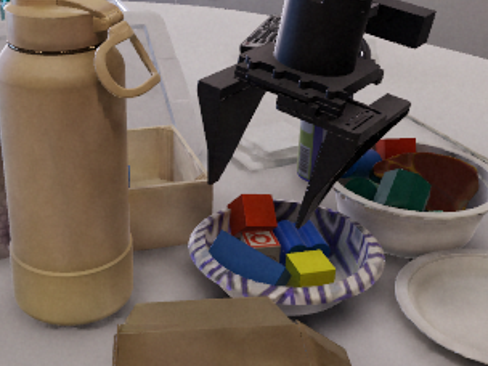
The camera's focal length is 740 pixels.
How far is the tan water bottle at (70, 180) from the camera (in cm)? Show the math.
Physical size ≈ 8.8 cm
Endpoints: (5, 186), (128, 175)
Apparent size = √((128 - 5)² + (186 - 175)²) = 123 px
Distance = focal length × physical size / apparent size = 740 × 8.8 / 123 = 52.9 cm
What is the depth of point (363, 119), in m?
0.484
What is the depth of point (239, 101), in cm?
54.4
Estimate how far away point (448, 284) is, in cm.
59.4
